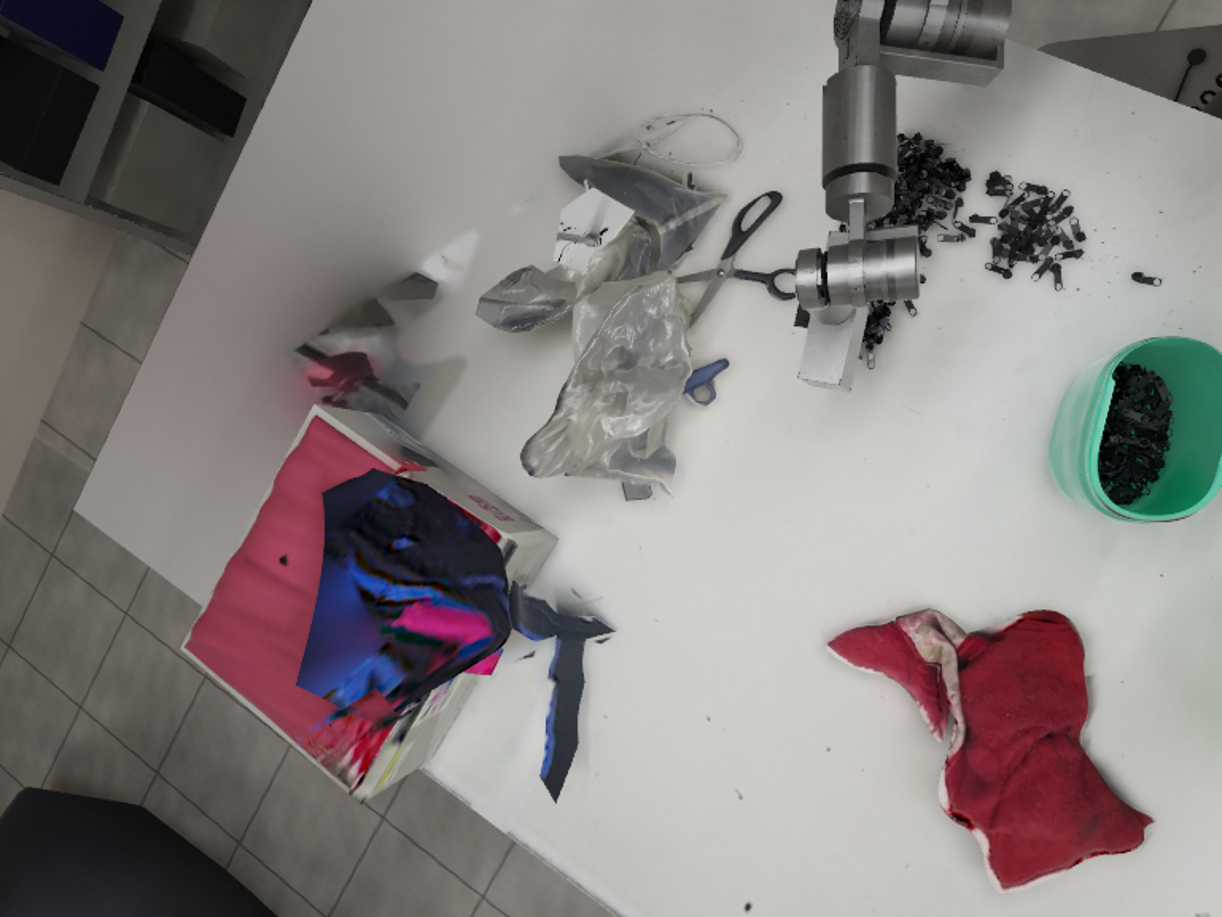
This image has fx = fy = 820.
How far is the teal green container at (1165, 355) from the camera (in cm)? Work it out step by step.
Actual size ≈ 17.0 cm
Opposite edges: (1134, 342), (1134, 521)
Size in pixels = 521 - 342 = 179 px
Depth = focal length * actual size / size in pixels = 820 * 17.0 / 179 = 77.9 cm
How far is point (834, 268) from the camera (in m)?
0.677
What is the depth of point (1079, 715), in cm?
93.3
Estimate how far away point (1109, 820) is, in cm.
91.1
